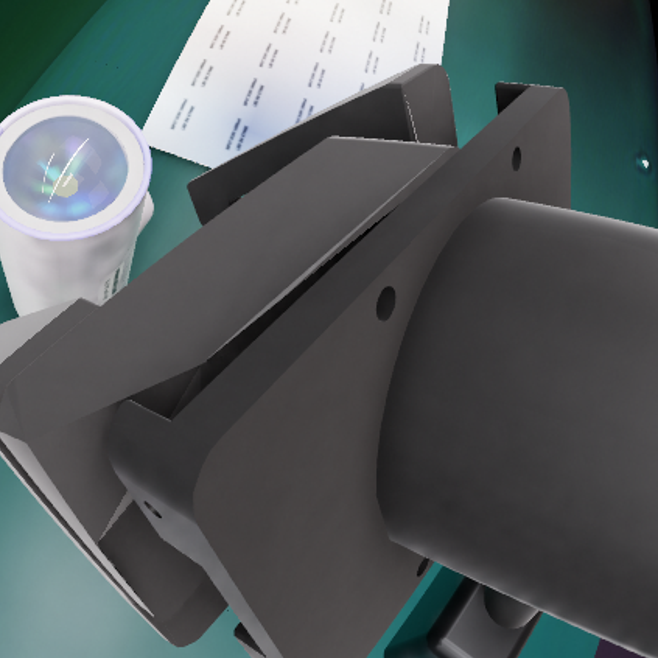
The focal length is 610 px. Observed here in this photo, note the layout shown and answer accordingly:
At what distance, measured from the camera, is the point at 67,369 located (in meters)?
0.062

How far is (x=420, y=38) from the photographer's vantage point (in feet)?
1.191

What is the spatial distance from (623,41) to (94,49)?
47.2 centimetres

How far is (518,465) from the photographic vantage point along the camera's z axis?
62 millimetres

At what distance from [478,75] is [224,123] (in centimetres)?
18.9

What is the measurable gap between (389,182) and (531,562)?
0.167ft

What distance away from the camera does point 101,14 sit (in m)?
0.282

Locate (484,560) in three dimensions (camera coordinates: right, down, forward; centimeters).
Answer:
(2.0, 2.8, 7.0)

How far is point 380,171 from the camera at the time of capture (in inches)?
3.24

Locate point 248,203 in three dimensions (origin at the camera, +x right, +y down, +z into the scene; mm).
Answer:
(-11, -17, 82)

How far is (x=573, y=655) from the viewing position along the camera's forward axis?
27.7cm

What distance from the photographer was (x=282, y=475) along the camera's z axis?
0.058 m

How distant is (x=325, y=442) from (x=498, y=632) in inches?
3.71

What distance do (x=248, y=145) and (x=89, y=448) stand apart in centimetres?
24.9

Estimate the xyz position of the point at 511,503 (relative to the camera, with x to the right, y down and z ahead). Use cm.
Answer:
(2.0, 1.9, 6.3)

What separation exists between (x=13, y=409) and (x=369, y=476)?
0.140ft

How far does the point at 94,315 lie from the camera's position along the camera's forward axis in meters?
0.067

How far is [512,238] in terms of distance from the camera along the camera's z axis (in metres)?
0.072
